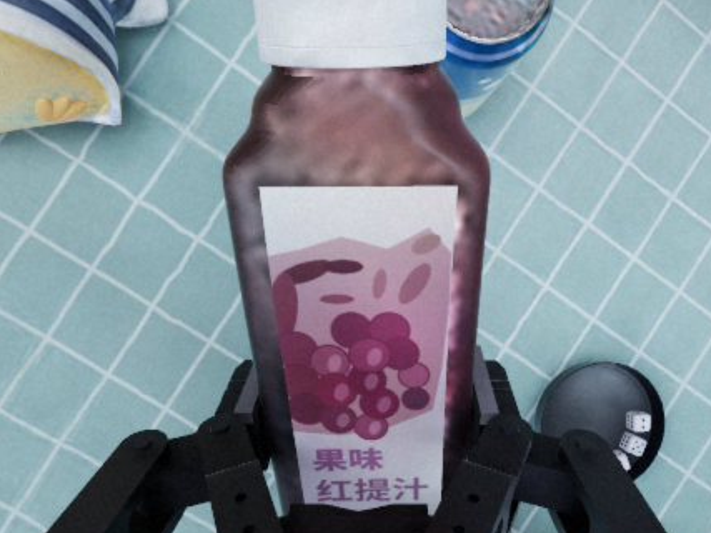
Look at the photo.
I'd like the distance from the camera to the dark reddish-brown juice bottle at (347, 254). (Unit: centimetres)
12.4 centimetres

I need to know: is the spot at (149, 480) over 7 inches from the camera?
nope

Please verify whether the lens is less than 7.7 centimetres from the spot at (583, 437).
nope

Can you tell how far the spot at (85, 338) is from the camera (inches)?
12.7 inches

